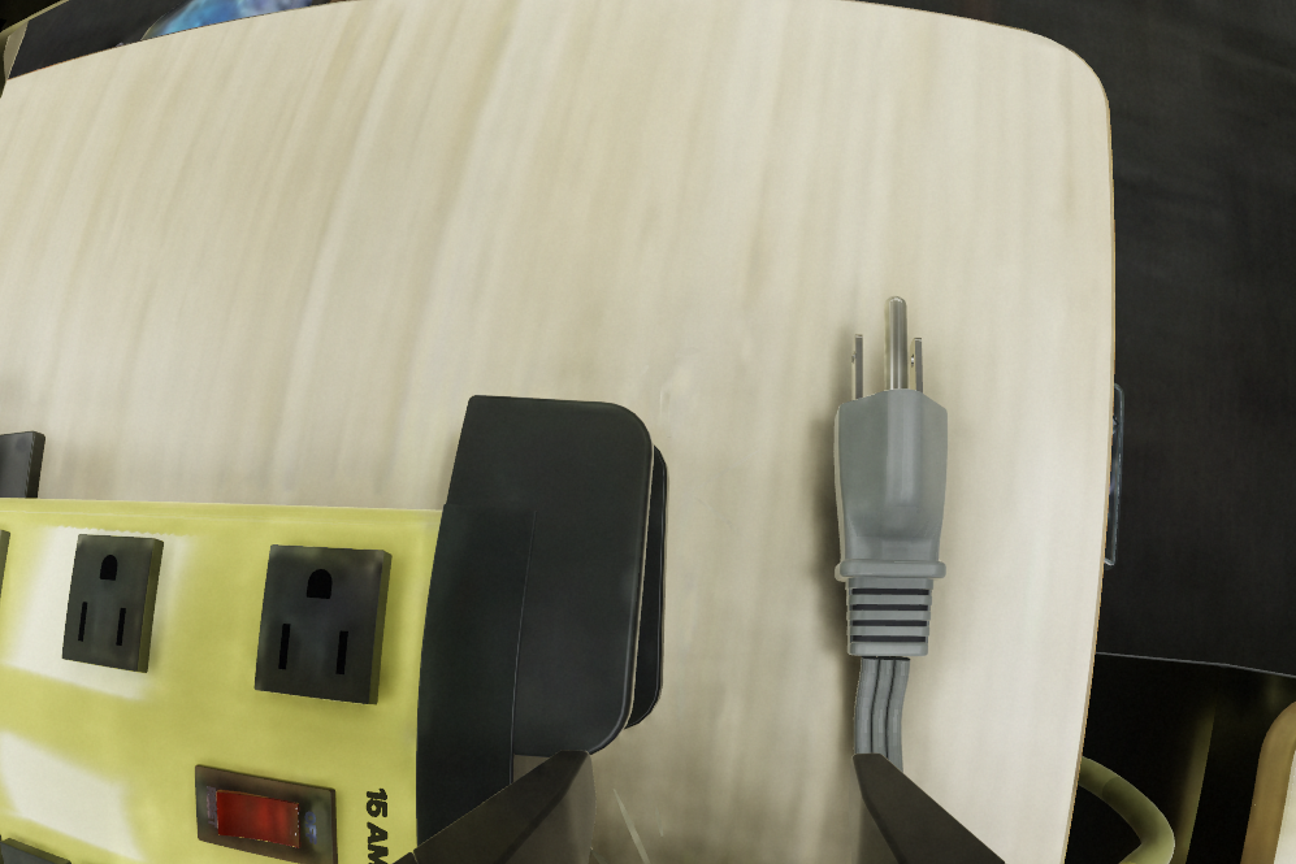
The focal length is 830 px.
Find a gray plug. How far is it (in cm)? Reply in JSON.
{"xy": [898, 582], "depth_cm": 16.1}
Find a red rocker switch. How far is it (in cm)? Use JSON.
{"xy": [232, 810], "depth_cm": 12.6}
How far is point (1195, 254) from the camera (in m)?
1.028
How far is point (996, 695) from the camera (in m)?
0.174
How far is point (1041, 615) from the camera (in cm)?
17.5
